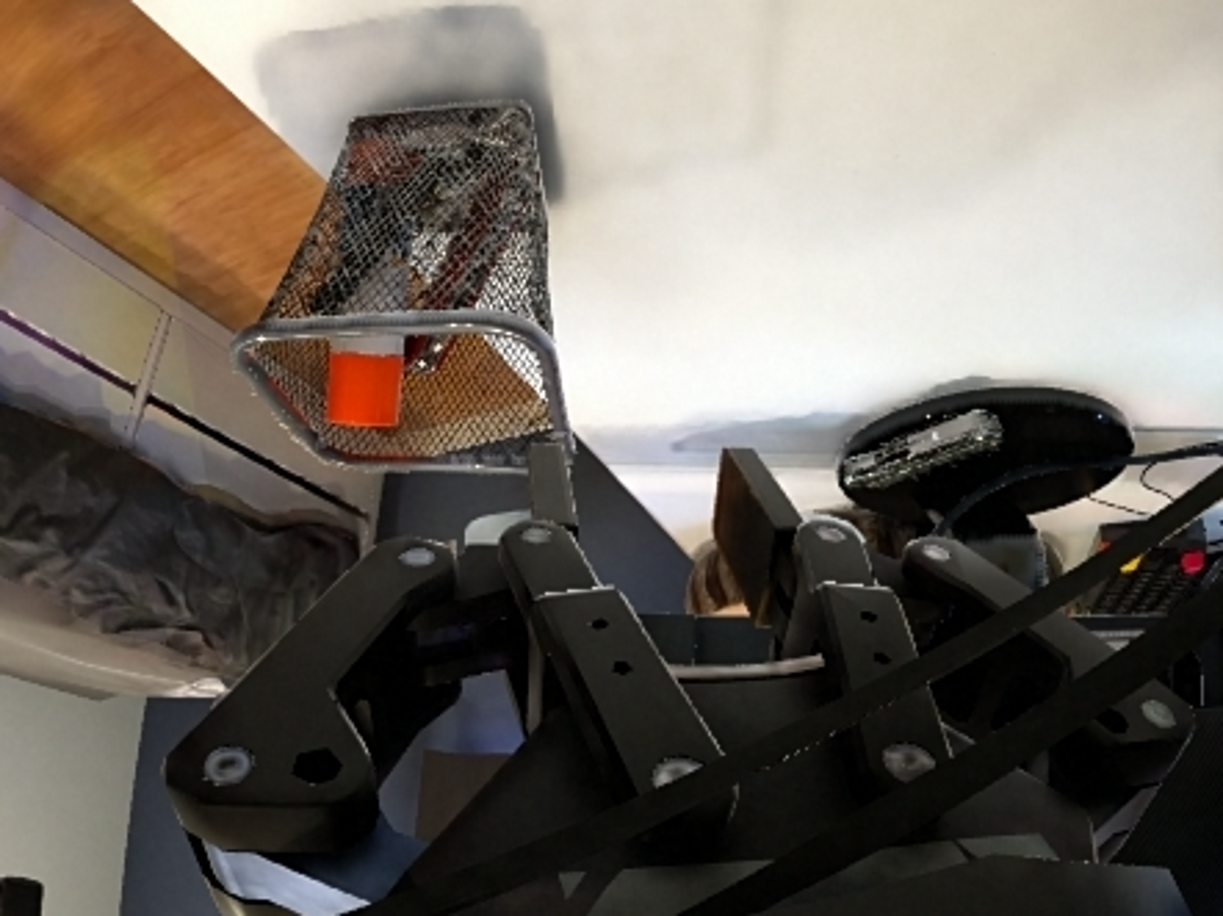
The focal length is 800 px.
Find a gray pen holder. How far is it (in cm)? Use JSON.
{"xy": [261, 330], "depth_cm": 21.4}
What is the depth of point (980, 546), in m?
0.418
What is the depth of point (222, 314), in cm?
171.0
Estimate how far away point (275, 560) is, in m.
1.804
